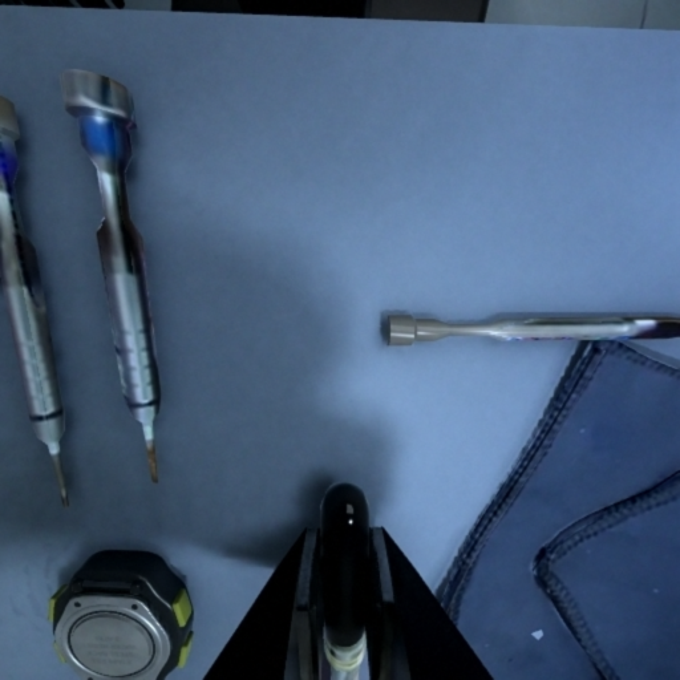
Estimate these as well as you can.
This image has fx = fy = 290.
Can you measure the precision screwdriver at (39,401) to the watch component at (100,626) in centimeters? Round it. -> 7 centimeters or so.
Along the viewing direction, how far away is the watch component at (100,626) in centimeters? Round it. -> Roughly 9 centimeters from the viewpoint.
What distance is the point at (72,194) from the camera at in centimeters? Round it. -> I'd estimate 7 centimeters.
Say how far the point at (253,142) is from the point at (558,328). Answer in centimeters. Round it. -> Somewhere around 9 centimeters.
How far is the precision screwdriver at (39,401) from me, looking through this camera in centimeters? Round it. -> 8 centimeters from the camera.
